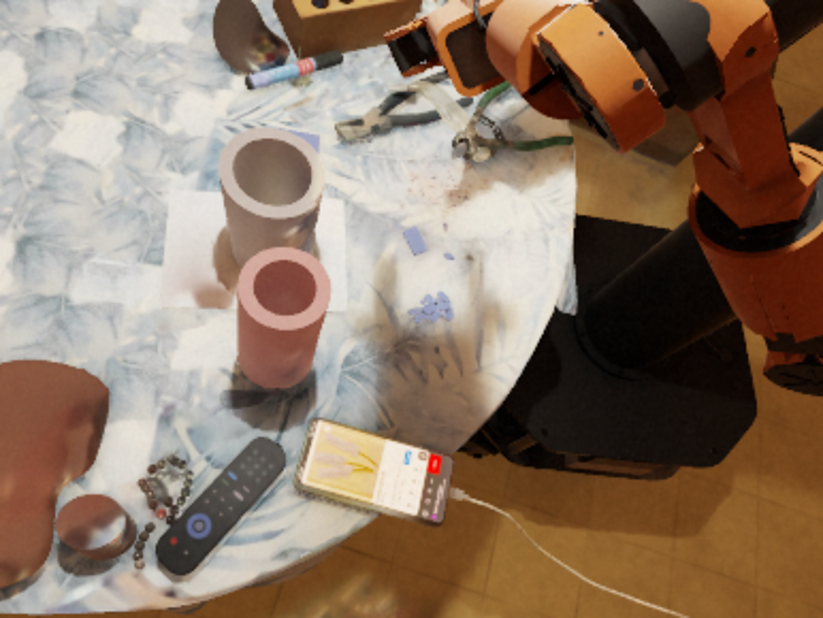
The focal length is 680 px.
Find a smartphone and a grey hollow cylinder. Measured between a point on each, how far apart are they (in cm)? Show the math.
Smartphone: pixel (423, 495), depth: about 69.1 cm
Grey hollow cylinder: pixel (250, 167), depth: about 69.6 cm
Offset in the image plane: about 37.9 cm
Depth offset = 69.6 - 69.1 = 0.5 cm
Straight-line distance = sqrt(offset in the image plane^2 + depth offset^2) = sqrt(37.9^2 + 0.5^2) = 37.9 cm
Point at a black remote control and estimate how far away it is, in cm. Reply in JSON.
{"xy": [220, 518], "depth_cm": 64.0}
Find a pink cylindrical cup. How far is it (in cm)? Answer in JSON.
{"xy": [276, 275], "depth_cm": 62.3}
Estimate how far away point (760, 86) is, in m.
0.224
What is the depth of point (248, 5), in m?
0.917
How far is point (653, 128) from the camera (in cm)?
22.0
